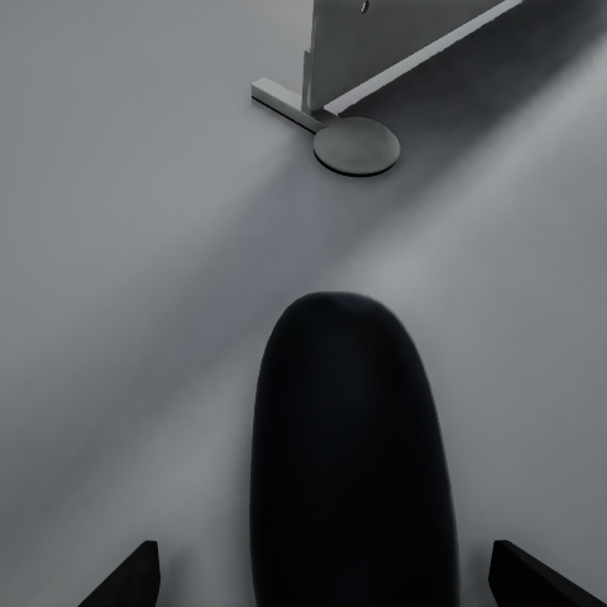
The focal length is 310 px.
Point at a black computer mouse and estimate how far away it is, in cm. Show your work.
Position in the image: (359, 429)
Endpoints: (251, 448), (445, 448)
Size in pixels = 445 - 251 = 194 px
Physical size: about 4.9 cm
Depth = focal length * physical size / size in pixels = 310 * 4.9 / 194 = 7.8 cm
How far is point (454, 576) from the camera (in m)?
0.069
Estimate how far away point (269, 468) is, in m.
0.075
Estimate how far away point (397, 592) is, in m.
0.063
